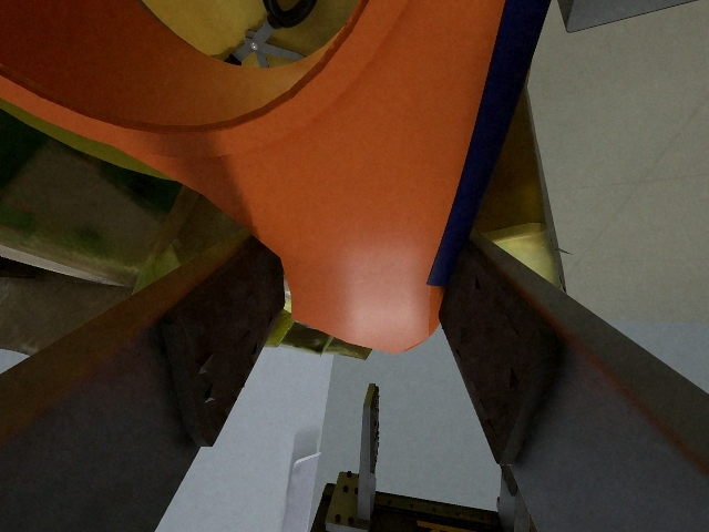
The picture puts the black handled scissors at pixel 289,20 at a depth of 7.4 inches.
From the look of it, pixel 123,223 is 9.9 inches from the camera.
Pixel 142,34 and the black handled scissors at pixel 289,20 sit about 6.5 inches from each other.
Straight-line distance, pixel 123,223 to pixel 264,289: 10.4 inches.
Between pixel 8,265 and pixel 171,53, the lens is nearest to pixel 171,53.
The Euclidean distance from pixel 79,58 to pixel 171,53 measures 0.9 inches.
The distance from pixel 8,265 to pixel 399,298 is 19.2 inches.
